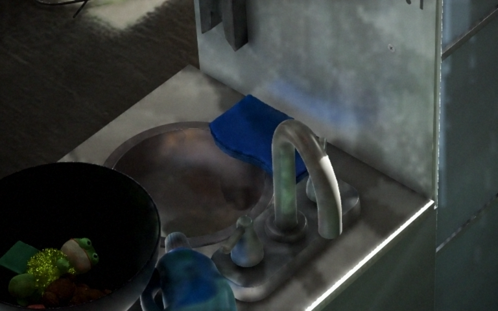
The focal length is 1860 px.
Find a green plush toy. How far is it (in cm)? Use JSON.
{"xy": [74, 251], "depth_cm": 154.0}
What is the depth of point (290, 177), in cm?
157.1
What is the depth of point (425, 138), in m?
1.623
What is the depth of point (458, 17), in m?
1.571
